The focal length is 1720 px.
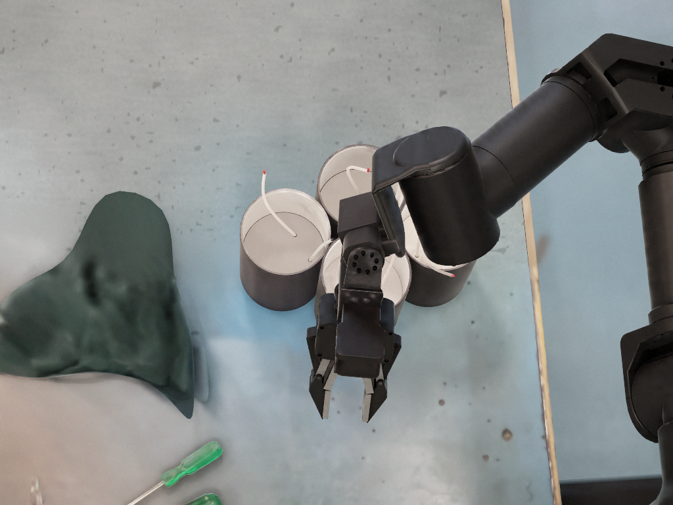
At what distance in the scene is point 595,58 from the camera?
5.590 feet

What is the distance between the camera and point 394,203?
67.08 inches

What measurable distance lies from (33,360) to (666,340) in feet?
2.523

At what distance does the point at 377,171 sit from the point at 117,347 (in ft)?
1.796

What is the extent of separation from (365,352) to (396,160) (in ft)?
0.611

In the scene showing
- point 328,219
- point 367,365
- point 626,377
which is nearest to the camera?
point 367,365

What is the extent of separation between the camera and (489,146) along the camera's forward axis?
5.527 ft

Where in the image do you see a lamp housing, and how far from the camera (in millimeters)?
(290, 261), 2047 millimeters

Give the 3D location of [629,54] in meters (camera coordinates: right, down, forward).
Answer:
(0.293, -0.197, 1.720)

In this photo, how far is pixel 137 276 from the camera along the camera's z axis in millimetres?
2100

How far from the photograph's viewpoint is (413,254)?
205.8cm

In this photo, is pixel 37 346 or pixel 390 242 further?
pixel 37 346

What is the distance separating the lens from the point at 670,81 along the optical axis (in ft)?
5.747

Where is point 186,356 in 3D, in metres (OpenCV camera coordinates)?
(-0.181, 0.126, 2.087)

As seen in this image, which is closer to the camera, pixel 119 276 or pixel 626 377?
pixel 626 377

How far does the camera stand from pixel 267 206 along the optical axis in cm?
198.3

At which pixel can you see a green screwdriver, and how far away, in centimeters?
(205,452), 204.3 centimeters

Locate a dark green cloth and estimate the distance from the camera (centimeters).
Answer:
[122, 280], 209.3 centimeters

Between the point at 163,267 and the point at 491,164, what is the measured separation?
577 millimetres

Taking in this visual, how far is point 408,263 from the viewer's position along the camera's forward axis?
1969 mm
